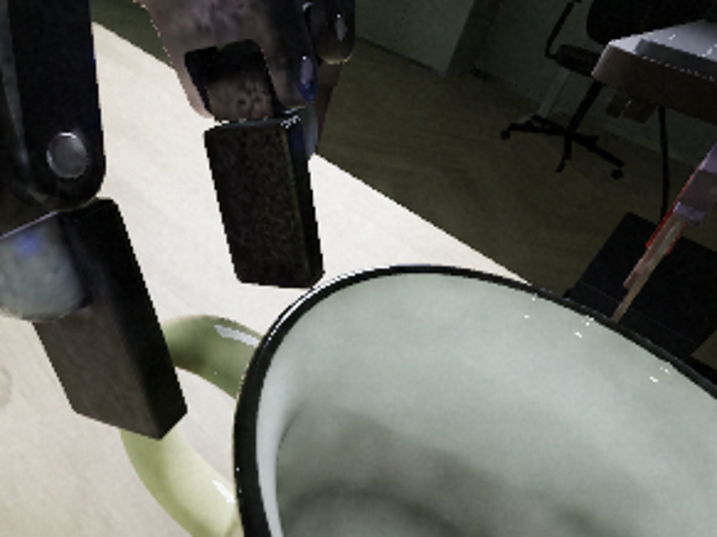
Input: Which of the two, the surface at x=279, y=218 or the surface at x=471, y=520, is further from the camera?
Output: The surface at x=471, y=520.
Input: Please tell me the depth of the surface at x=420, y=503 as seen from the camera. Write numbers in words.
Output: One hundred fifty-one millimetres.
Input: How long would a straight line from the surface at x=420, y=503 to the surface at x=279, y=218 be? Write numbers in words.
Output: Ninety-six millimetres.
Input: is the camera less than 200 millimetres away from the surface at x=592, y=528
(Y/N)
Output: Y.
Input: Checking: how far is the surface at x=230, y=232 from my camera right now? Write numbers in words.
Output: One hundred fifteen millimetres.
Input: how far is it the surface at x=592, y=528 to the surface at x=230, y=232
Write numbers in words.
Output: One hundred five millimetres.
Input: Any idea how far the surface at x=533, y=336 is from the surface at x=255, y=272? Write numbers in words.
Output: Sixty-three millimetres.
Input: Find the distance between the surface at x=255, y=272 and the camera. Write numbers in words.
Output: One hundred seventeen millimetres.
